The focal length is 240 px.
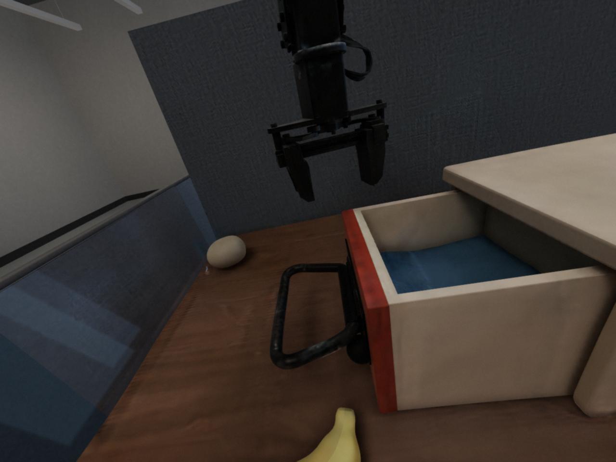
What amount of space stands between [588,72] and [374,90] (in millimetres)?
295

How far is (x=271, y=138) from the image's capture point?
364 millimetres

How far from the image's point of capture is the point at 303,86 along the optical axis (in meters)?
0.192

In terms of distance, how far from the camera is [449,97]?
1.136ft

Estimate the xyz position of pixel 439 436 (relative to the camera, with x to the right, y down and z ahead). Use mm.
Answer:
(71, 111, 132)

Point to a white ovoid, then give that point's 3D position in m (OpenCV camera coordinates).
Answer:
(224,252), at (-0.108, 0.028, 0.315)

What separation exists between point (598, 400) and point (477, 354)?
0.189ft

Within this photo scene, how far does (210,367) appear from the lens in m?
0.200

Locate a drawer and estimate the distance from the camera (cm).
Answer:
(550, 332), 11.4 cm

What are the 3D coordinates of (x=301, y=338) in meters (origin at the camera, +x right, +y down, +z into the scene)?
(-0.006, 0.091, 0.207)

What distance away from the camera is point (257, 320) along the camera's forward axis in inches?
9.30

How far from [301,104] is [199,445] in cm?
25.8

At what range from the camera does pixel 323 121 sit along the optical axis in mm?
188

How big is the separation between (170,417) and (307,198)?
189 mm

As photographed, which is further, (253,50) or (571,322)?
(253,50)

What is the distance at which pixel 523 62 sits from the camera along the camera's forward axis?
1.083ft

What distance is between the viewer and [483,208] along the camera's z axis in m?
0.201

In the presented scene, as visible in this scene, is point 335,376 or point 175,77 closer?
point 335,376

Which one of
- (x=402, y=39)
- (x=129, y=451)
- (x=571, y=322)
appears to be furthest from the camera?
(x=402, y=39)
